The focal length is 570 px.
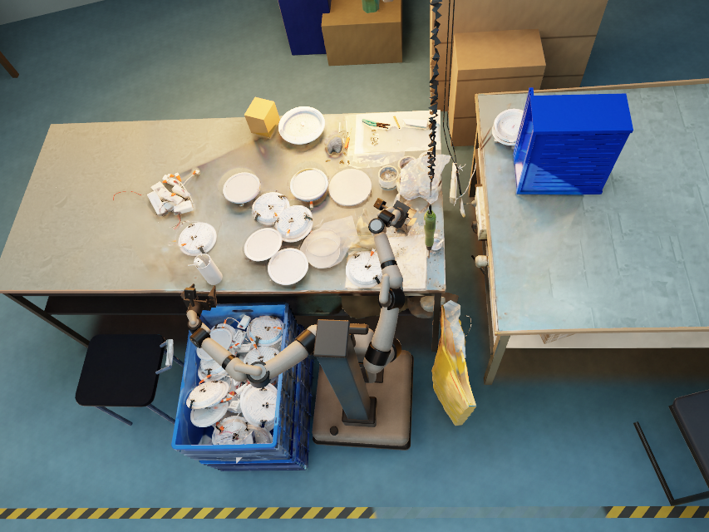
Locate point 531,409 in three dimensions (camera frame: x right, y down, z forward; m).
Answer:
(0.905, 0.733, 2.896)

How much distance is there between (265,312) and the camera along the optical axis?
266.9 centimetres

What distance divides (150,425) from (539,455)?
2.037 metres

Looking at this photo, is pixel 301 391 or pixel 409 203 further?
pixel 301 391

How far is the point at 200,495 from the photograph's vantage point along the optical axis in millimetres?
2871

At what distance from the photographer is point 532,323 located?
224.7 centimetres

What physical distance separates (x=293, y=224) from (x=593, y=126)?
4.177 ft

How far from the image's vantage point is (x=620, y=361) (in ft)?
9.715

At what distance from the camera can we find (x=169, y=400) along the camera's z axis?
3120mm

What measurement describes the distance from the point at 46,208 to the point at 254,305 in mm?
1148

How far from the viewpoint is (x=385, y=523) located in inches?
107.21

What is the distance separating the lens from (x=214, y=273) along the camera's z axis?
240.6 centimetres

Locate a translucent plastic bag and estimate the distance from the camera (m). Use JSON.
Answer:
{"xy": [318, 246], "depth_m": 2.457}

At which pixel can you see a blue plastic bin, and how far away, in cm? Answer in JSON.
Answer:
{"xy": [551, 148], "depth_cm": 225.2}

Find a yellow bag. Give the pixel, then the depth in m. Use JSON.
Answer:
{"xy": [450, 346], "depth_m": 2.399}

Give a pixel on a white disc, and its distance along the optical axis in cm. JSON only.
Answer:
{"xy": [205, 234], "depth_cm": 257.2}

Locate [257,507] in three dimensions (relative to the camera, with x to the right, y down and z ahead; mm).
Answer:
(-483, 1198, 2817)

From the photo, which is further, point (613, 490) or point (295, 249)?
point (613, 490)

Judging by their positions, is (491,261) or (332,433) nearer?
(491,261)

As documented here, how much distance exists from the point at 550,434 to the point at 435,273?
112.5cm

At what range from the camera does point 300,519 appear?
2769 millimetres
